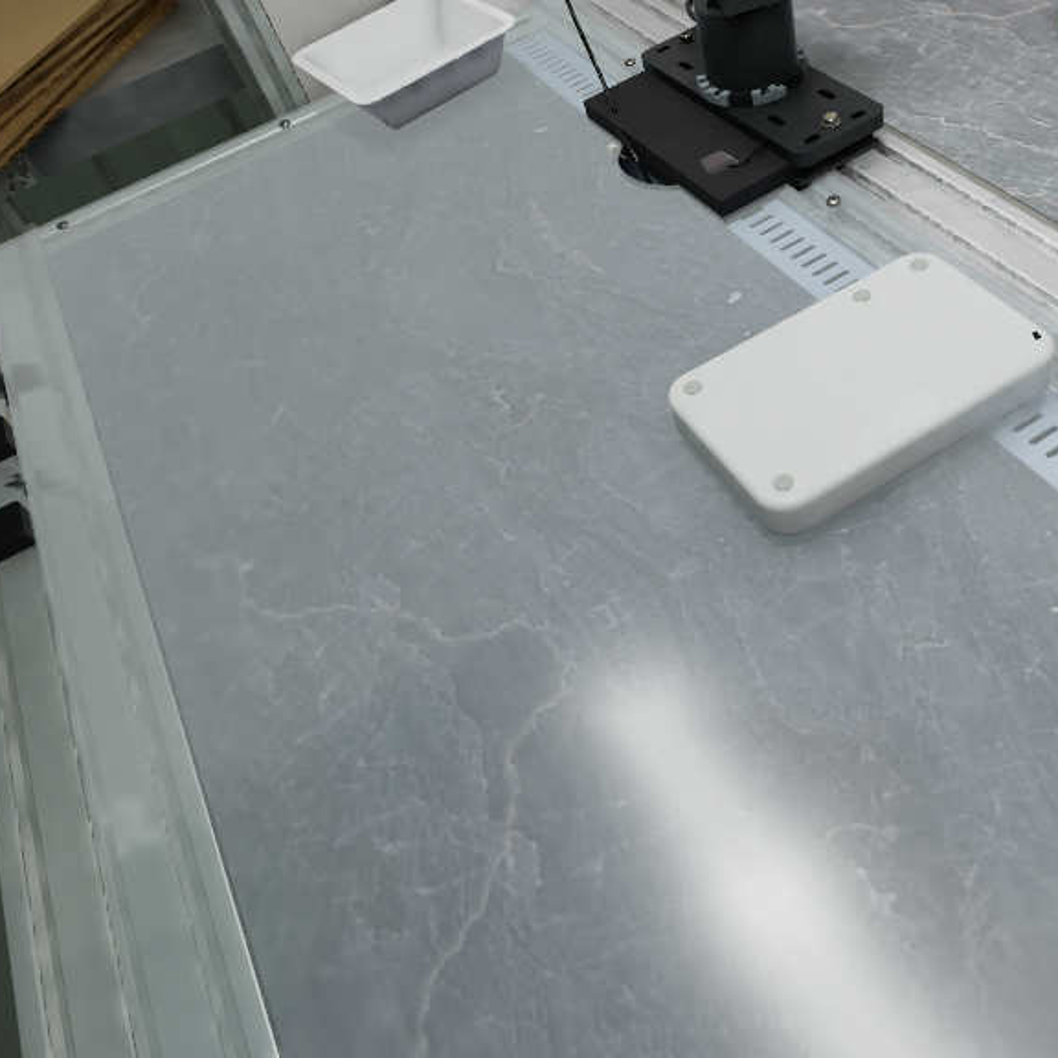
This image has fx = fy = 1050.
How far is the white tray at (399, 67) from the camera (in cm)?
81.8
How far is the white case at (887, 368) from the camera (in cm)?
52.5
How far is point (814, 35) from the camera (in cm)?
77.8
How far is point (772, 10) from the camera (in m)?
0.647
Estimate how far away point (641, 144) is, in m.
0.698
